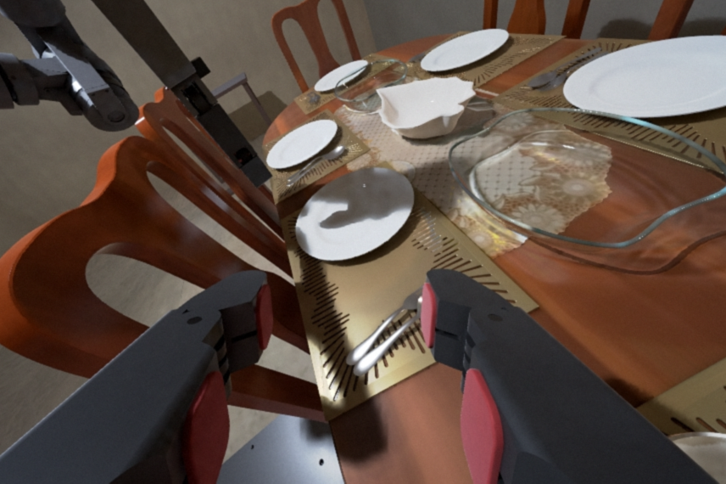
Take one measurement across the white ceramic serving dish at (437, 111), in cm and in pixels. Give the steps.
Real span ≈ 20.6 cm
Edge pixels: (381, 116), (468, 101)
Span in the image = √((468 - 381)² + (116 - 101)²) = 88 px
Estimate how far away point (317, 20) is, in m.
1.242
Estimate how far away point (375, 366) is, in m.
0.345
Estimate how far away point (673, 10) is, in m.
0.559
